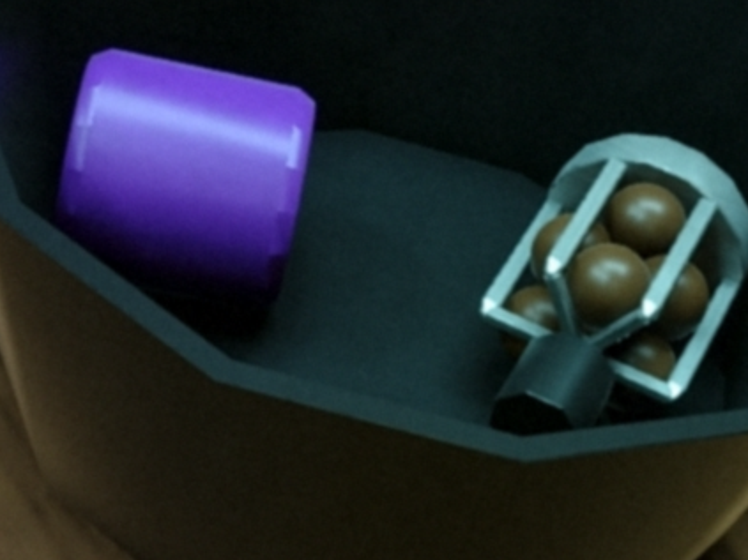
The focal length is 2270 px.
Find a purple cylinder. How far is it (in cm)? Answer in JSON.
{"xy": [170, 156], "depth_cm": 28.8}
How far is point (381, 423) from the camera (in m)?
0.236
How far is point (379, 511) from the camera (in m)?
0.249
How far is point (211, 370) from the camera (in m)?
0.235
